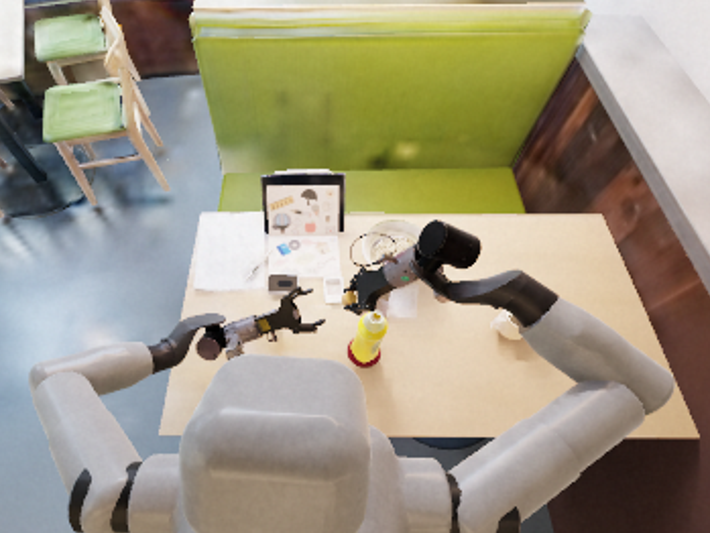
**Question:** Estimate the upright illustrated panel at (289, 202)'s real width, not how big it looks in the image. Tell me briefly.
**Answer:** Around 15.0 cm across.

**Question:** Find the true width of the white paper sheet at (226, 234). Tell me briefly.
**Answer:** roughly 20.7 cm

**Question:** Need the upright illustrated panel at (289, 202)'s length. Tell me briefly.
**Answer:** Looks like 21.2 cm.

